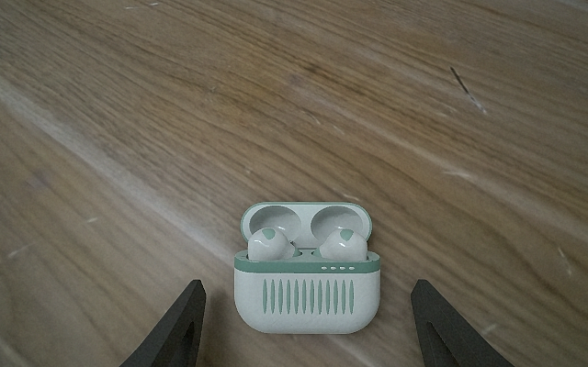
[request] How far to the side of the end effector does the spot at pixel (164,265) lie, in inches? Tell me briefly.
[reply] About 2.7 inches left, I think.
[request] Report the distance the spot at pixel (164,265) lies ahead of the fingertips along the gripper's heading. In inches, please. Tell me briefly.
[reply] The spot at pixel (164,265): 0.6 inches.
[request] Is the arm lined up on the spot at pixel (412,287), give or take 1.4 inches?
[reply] nope
